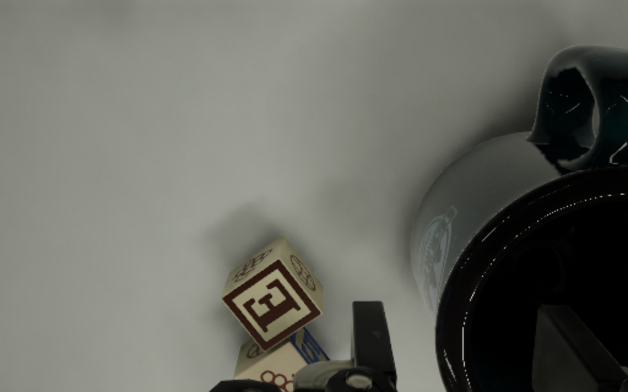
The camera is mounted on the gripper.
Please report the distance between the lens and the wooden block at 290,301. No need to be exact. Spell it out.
Twenty-eight centimetres.
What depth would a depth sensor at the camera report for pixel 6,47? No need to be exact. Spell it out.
Twenty-eight centimetres.
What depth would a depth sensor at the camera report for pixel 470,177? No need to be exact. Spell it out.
Twenty-six centimetres.
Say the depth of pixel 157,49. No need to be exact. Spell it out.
Twenty-eight centimetres.
